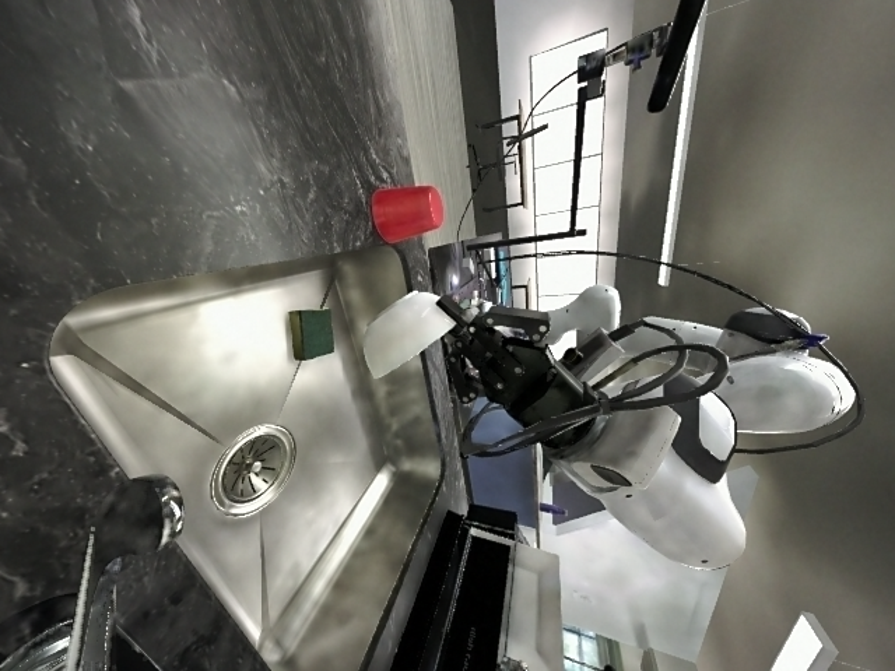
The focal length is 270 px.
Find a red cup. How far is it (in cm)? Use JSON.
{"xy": [406, 208], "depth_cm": 37.1}
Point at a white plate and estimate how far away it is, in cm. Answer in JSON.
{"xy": [527, 639], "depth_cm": 43.6}
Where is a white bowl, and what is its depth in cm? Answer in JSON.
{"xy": [431, 323], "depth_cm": 25.2}
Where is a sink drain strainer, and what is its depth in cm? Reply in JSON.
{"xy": [241, 477], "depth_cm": 37.6}
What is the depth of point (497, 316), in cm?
24.6
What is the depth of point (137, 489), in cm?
9.9
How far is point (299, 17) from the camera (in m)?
0.276
